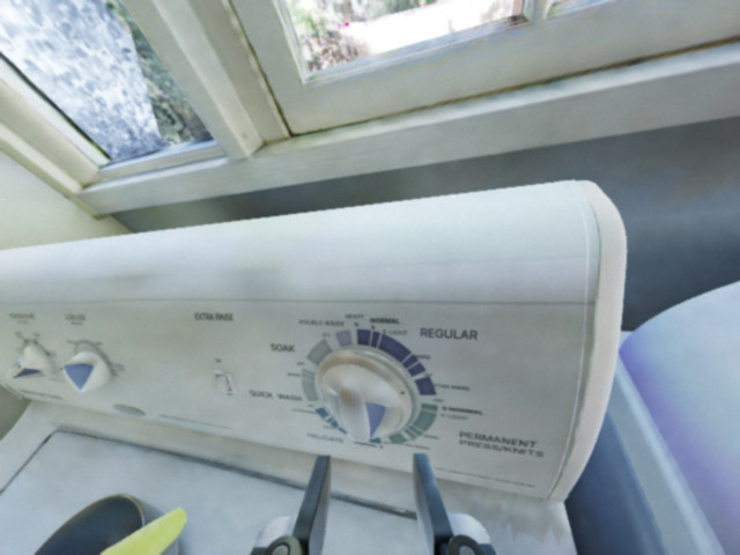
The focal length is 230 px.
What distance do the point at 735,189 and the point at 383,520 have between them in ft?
1.722

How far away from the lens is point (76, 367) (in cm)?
22.1

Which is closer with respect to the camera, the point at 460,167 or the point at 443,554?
the point at 443,554

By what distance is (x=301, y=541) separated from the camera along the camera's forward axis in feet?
0.247

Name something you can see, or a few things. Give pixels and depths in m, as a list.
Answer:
- small washer knob (86, 382): 0.218 m

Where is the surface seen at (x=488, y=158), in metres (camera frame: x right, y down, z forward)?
(0.148, -0.148, 0.286)

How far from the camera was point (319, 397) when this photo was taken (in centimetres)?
16.5

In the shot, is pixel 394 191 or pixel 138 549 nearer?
pixel 138 549

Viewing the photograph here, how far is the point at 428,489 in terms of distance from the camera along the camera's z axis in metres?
0.092

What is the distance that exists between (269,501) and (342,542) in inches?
2.97

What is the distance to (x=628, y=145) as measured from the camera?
9.97 inches

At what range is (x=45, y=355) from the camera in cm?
25.1

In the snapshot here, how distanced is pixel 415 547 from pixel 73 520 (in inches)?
10.93

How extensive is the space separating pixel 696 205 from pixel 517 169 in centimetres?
23.2

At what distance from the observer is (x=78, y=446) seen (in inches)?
11.35

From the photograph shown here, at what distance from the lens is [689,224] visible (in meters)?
0.311

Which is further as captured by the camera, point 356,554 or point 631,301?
point 631,301

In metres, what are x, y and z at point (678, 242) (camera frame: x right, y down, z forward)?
(0.448, -0.051, 0.333)
